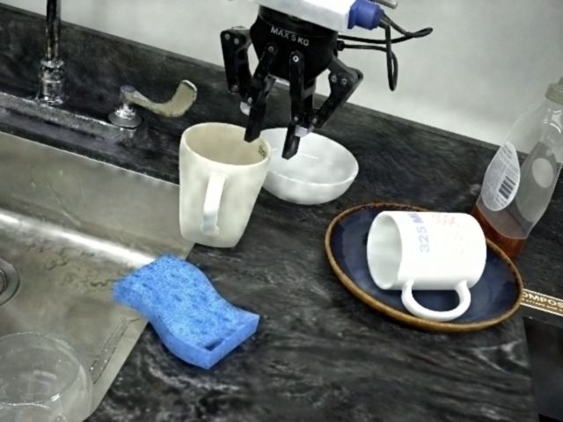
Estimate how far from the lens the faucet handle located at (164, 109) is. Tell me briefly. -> Roughly 81.5 cm from the viewpoint.
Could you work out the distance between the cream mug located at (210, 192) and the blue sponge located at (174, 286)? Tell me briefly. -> I'd say 9.2 cm.
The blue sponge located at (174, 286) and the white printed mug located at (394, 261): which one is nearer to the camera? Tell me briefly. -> It looks like the blue sponge is nearer.
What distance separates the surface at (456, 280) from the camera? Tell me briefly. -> 67.9 cm or so.
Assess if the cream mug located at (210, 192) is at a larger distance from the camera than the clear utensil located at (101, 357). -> No
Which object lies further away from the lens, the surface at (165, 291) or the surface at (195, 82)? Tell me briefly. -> The more distant is the surface at (195, 82).
